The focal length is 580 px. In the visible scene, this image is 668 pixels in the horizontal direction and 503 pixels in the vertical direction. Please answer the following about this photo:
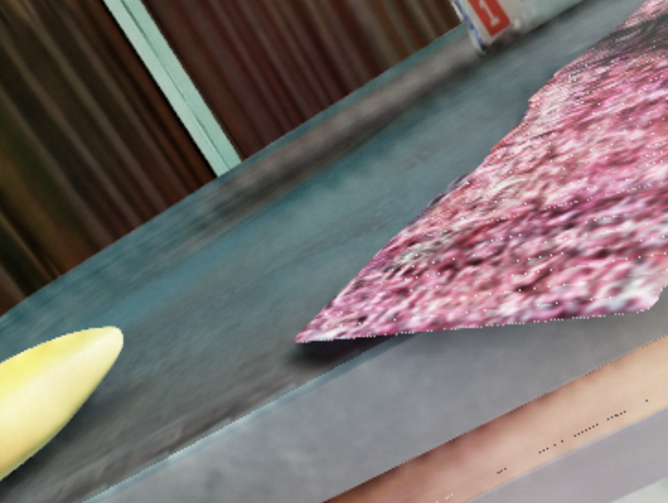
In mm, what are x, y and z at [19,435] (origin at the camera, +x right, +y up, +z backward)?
(-103, -60, -184)

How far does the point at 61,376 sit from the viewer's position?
0.632ft

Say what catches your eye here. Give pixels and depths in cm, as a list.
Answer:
- yellow banana (23, 406): 18.4 cm
- pink mottled strip (552, 275): 11.5 cm

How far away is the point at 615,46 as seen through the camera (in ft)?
0.776

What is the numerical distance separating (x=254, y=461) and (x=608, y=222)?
3.86 inches

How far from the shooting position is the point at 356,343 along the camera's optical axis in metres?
0.143

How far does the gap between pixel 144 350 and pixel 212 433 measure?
0.350ft

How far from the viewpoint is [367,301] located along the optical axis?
151 millimetres

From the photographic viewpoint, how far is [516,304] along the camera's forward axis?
4.44 inches

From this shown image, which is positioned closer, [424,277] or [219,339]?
[424,277]

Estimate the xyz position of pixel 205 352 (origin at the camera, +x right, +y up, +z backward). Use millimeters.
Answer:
(-44, -34, -196)

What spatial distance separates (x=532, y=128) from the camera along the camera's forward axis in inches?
7.97

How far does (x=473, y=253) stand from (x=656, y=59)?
10.6 centimetres

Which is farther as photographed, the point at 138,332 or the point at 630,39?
the point at 138,332

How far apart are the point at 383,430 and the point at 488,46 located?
0.337 meters

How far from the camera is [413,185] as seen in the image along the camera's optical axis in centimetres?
23.7

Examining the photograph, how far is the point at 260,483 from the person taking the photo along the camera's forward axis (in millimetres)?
149

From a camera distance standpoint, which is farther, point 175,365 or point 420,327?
point 175,365
